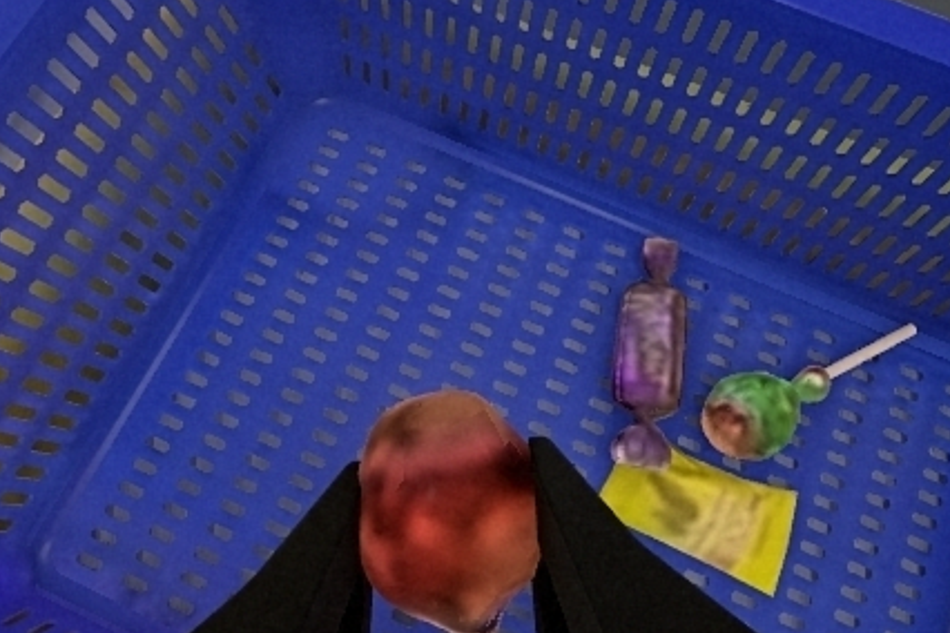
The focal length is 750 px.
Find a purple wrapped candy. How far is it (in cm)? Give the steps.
Position in the image: (652, 359)
Endpoints: (638, 467), (661, 238)
Size in the image = sqrt((661 - 638)^2 + (467 - 238)^2) = 230 px
True size ≈ 7.9 cm
Distance = focal length * true size / size in the image = 750 * 7.9 / 230 = 25.8 cm
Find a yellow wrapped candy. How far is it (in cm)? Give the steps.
Position in the image: (679, 511)
Endpoints: (682, 552), (722, 470)
Size in the image = sqrt((722 - 682)^2 + (552 - 470)^2) = 91 px
True size ≈ 2.9 cm
Distance = focal length * true size / size in the image = 750 * 2.9 / 91 = 23.9 cm
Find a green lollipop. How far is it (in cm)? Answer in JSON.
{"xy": [757, 408], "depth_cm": 23.6}
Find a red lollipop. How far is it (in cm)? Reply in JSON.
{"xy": [462, 536], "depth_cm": 9.1}
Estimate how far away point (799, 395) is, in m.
0.248
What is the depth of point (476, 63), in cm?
24.7
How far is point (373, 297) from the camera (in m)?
0.266
